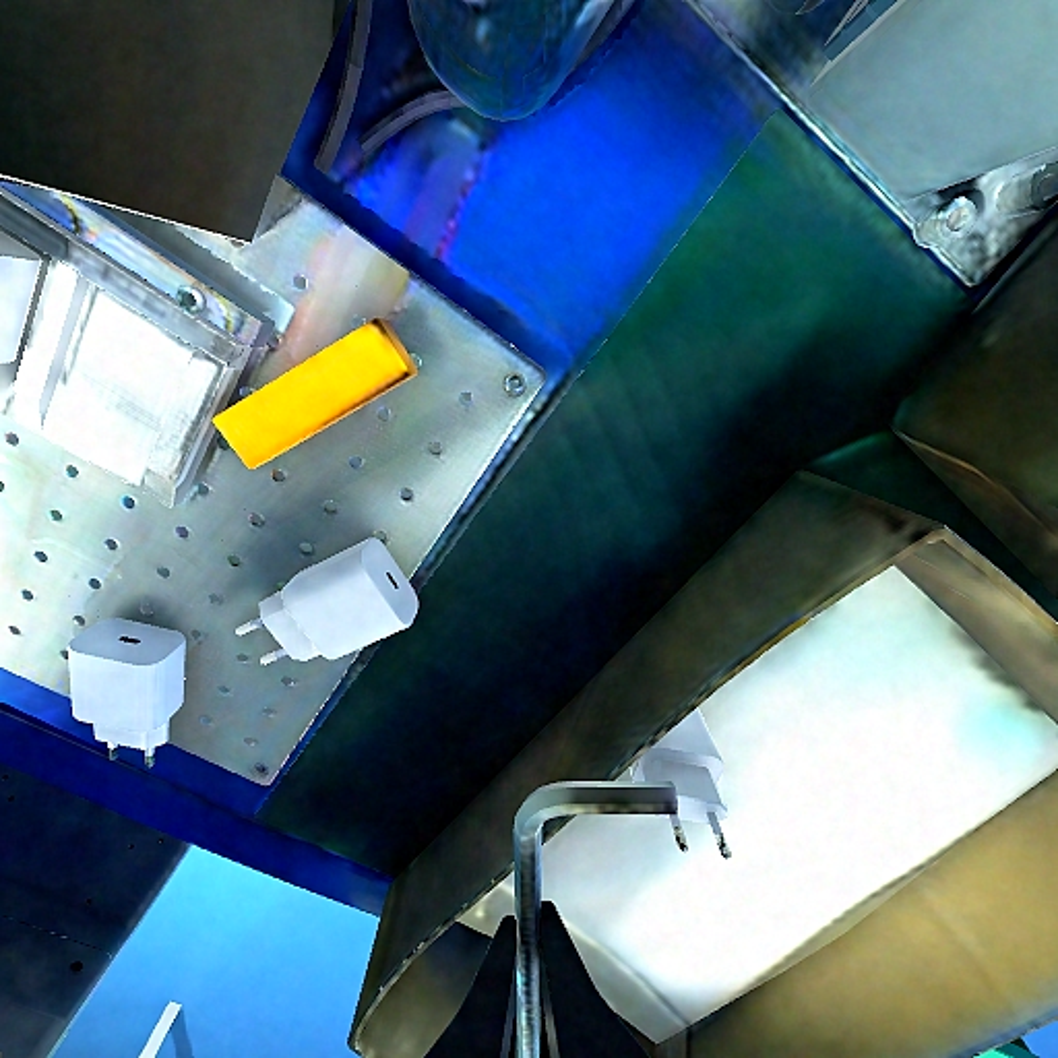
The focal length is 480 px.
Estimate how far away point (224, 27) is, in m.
0.123
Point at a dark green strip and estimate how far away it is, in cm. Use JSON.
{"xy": [654, 484], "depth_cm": 22.3}
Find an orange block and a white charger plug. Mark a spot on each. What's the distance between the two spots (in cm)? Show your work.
Orange block: at (372, 375), depth ≈ 18.3 cm
White charger plug: at (331, 614), depth ≈ 20.5 cm
Offset across the image ≈ 9.8 cm
Depth offset = 20.5 − 18.3 = 2.2 cm
Total distance = √(offset across the image² + depth offset²) = √(9.8² + 2.2²) = 10.0 cm
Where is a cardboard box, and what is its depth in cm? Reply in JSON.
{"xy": [751, 573], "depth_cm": 20.1}
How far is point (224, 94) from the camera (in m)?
0.134
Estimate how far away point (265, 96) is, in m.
0.148
